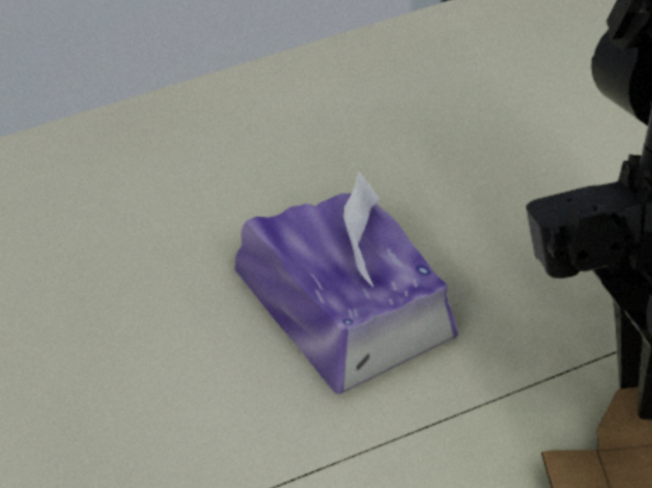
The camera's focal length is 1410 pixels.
1. Give the depth of the surface at (430, 137) relative to the camera. I need it in millimeters. Format: JSON
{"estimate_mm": 1057}
2. Give the depth of the surface at (246, 85) relative to the camera. I need it in millimeters. Format: JSON
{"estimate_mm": 1108}
3. Give the depth of the surface at (375, 51) relative to the camera. I need it in millimeters. Format: JSON
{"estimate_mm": 1136}
4. Give the depth of the surface at (217, 250) relative to the camera. I need it in millimeters. Format: JSON
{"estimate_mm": 977}
5. Give the depth of the surface at (391, 340) relative to the camera. I need it in millimeters. Format: JSON
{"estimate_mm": 880}
